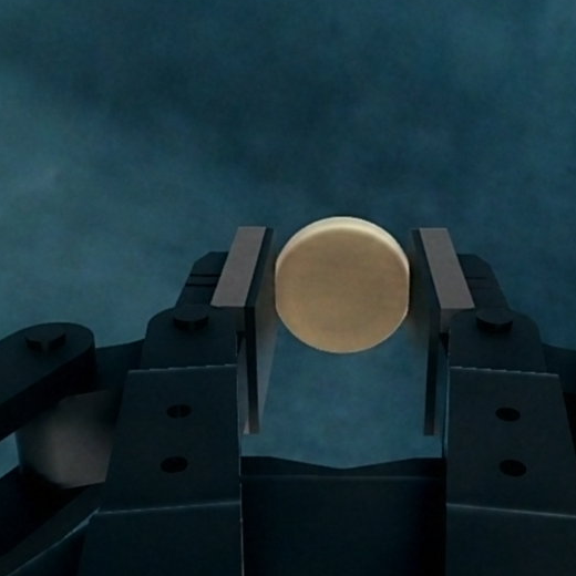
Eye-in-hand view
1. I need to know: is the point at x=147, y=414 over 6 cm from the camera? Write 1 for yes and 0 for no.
1
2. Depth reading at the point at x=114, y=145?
19.3 cm
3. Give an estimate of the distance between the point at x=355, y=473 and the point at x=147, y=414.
2.2 cm
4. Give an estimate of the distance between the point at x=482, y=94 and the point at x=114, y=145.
8.9 cm
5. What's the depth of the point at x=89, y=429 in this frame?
11.2 cm
